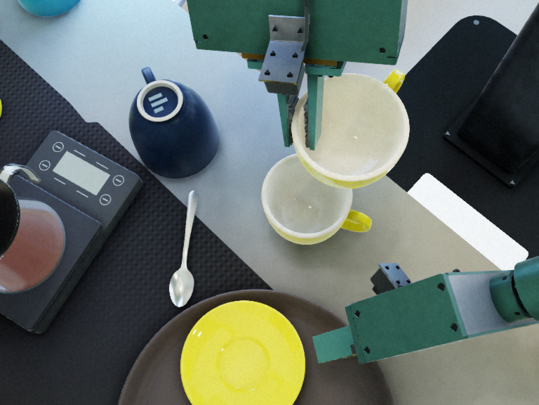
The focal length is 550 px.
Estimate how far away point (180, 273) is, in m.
0.606
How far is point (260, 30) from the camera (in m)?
0.391
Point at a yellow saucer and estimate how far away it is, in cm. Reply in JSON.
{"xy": [238, 367], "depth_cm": 56.7}
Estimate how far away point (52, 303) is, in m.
0.588
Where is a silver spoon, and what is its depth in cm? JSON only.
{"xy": [178, 291], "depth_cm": 60.3}
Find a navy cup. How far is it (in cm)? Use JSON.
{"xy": [169, 143], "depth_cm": 58.1}
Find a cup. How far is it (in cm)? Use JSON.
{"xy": [285, 201], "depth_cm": 61.7}
